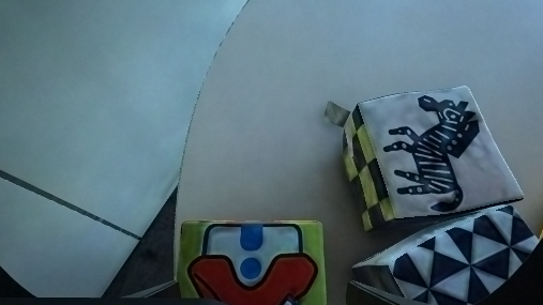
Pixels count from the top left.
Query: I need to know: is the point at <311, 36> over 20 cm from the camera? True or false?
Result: True
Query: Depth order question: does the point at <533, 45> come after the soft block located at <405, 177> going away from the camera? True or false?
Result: True
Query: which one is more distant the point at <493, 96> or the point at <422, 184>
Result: The point at <493, 96> is the farther one.
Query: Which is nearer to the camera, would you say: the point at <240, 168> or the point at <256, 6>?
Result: Going with the point at <240, 168>.
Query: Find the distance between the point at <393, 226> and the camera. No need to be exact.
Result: Close to 22 cm.
